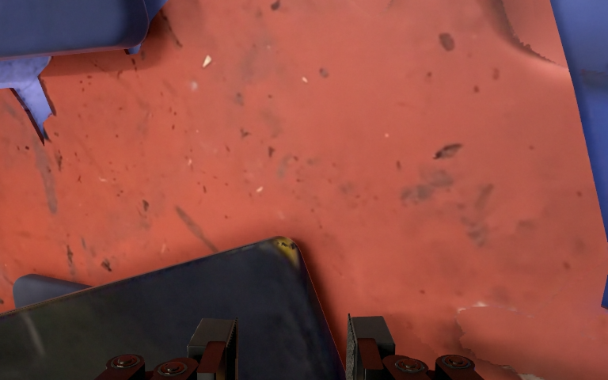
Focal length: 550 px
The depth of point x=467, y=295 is 15.3 cm.
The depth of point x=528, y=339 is 14.8 cm.
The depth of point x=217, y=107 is 17.5 cm.
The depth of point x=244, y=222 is 17.8 cm.
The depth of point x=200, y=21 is 17.3 cm.
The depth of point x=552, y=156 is 13.9 cm.
